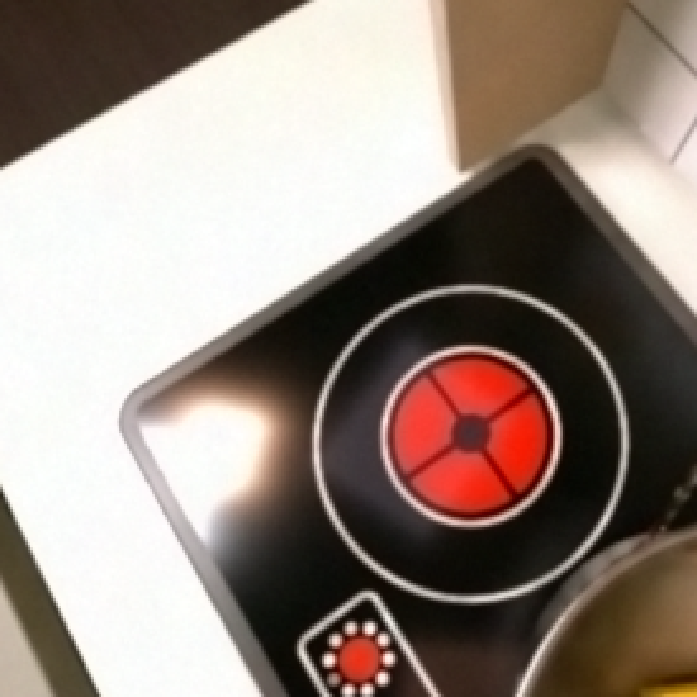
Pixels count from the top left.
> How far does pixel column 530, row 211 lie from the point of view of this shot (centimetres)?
17.6 cm
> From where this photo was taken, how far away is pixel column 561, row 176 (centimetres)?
17.7 cm
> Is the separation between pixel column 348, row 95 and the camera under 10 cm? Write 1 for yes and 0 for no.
0
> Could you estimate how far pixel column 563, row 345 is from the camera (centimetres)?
15.9 cm
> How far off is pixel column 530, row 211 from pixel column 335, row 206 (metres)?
0.076 m
